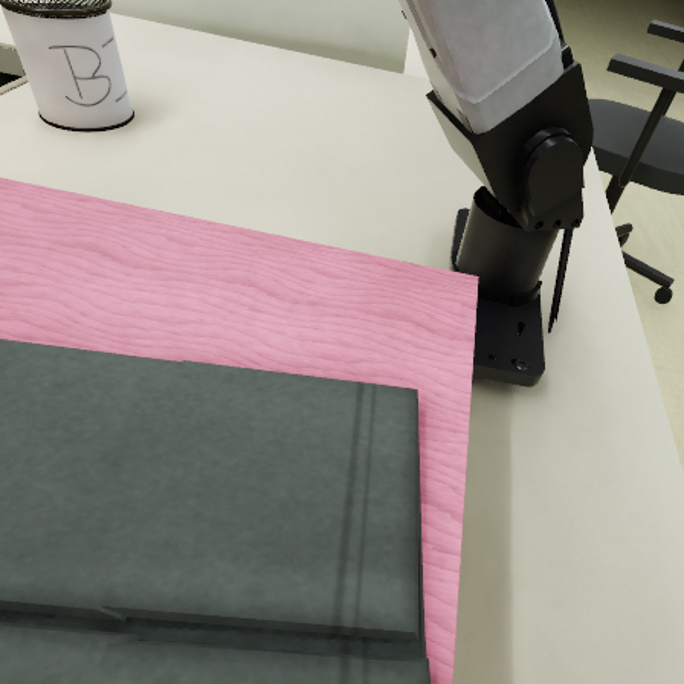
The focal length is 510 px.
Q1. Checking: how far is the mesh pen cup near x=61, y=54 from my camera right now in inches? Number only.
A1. 20.1

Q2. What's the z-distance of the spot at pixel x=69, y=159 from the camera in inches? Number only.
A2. 20.0

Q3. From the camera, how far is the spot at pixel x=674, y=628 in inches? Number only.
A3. 8.5

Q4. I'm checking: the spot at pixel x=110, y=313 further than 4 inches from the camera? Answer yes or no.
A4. Yes

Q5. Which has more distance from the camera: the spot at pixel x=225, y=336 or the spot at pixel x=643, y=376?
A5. spot at pixel x=643, y=376

